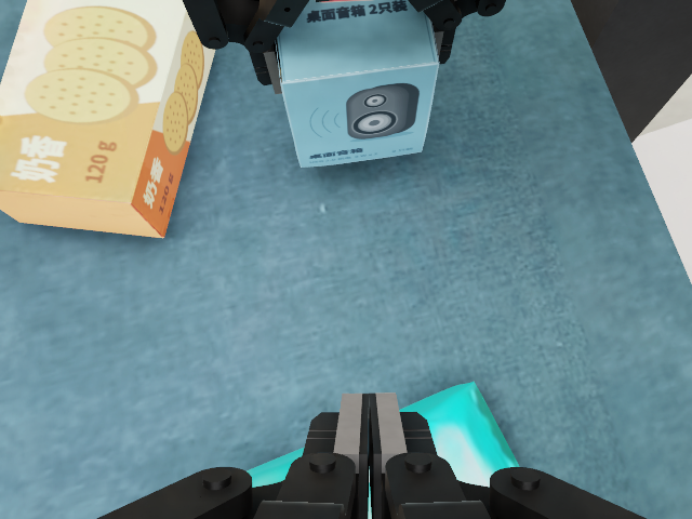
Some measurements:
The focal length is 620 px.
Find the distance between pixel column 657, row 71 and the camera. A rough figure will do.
About 59cm
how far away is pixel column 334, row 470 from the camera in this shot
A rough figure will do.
About 11cm
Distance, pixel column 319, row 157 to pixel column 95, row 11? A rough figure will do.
About 15cm
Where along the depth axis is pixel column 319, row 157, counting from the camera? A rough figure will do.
About 34cm
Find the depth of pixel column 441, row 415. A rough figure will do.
About 30cm
